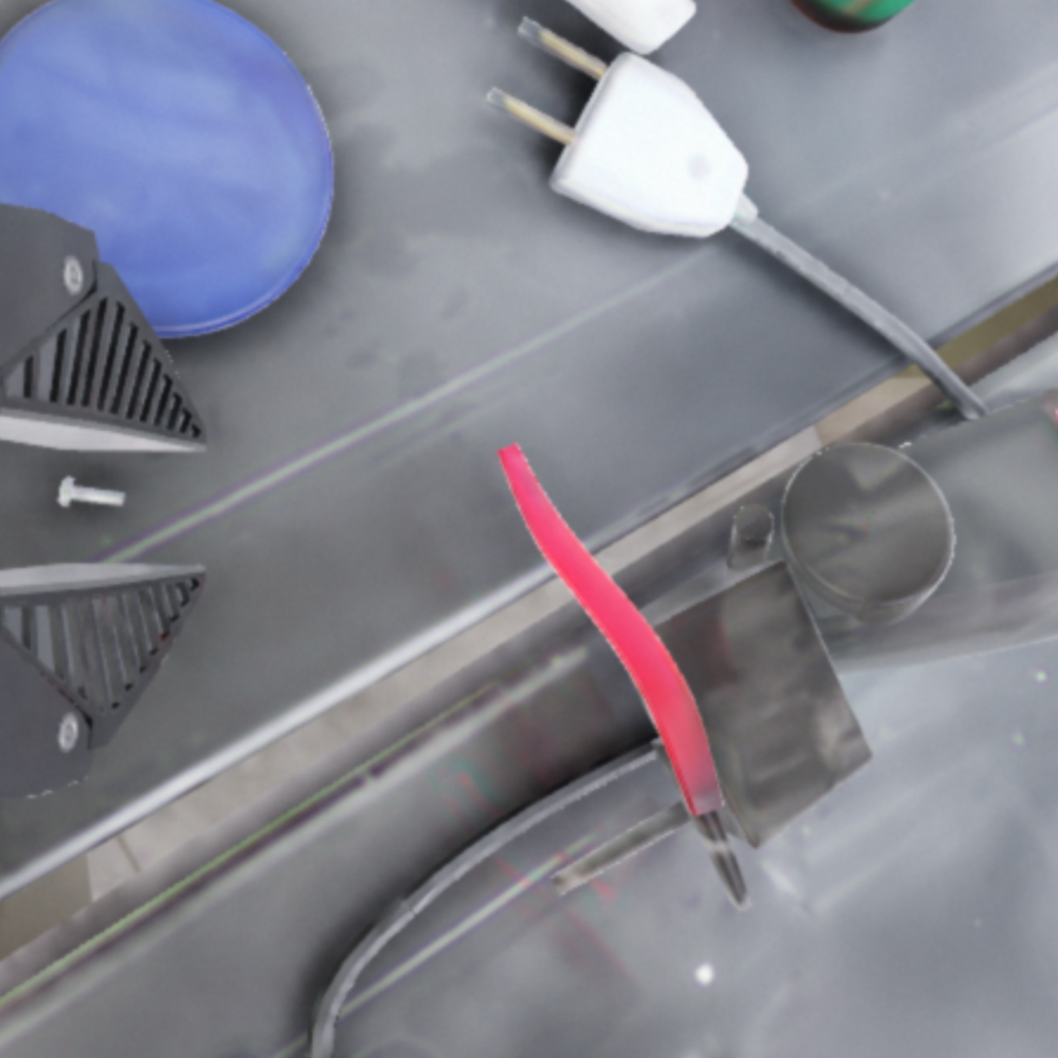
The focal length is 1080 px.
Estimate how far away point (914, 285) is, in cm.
28.5
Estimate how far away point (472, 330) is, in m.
0.249
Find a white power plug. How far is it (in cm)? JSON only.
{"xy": [623, 138], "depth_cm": 24.3}
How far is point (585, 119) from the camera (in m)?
0.243
